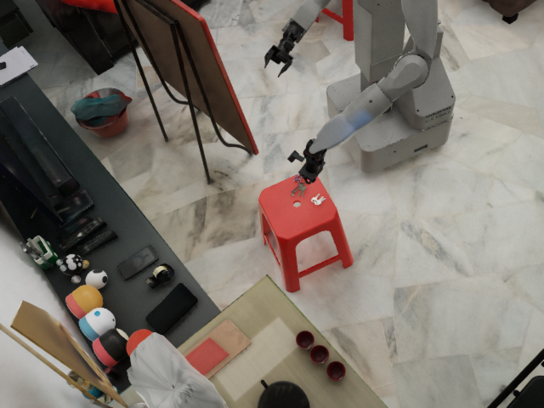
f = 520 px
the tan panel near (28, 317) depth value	3 feet
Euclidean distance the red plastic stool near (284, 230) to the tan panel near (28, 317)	4 feet
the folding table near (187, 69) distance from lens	8 feet
